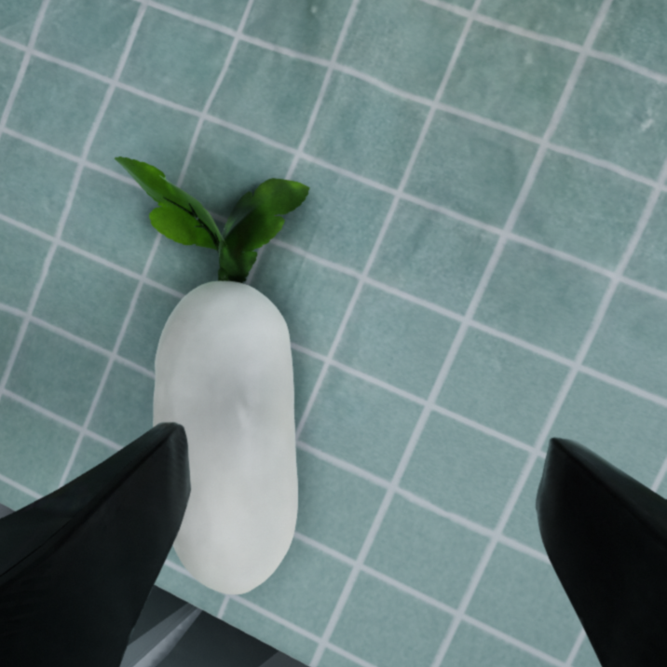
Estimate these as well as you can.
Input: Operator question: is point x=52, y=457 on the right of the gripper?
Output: Nope.
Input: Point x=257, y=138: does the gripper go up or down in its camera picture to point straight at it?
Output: Up.
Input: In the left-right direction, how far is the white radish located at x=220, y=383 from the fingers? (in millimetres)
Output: 47 mm to the left.
